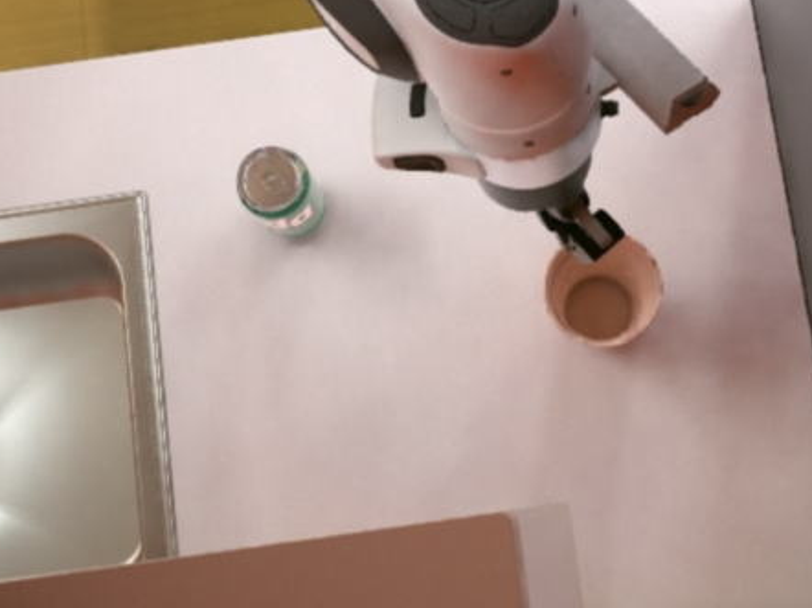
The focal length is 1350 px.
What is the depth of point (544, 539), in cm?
55.5
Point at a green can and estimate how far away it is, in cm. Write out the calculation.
Location: (278, 177)
Endpoints: (257, 216), (306, 167)
Span in the image = √((306 − 257)² + (216 − 167)²) = 69 px
True span ≈ 5.3 cm
Distance = focal length × true span / span in the image = 1350 × 5.3 / 69 = 103.7 cm
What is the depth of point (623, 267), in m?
1.041
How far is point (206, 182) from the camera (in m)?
1.117
